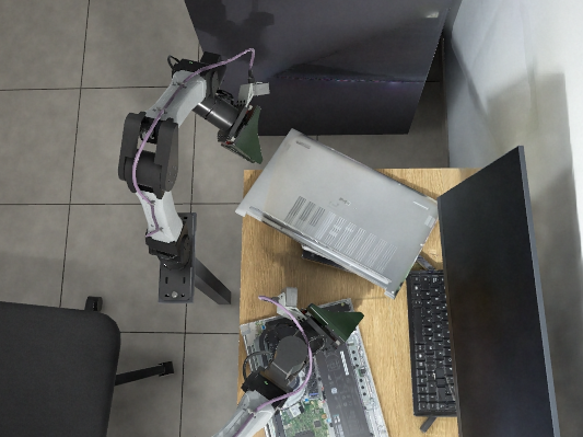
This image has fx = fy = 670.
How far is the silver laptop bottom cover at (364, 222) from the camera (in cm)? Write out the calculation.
Physical size ≈ 39.4 cm
Edge pixels: (265, 167), (419, 252)
Apparent size = √((419 - 265)² + (252 - 167)²) = 176 px
Depth = focal length × physical size / apparent size = 670 × 39.4 / 176 = 150.0 cm
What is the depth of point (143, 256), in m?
2.32
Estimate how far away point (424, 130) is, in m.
2.34
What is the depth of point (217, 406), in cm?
217.3
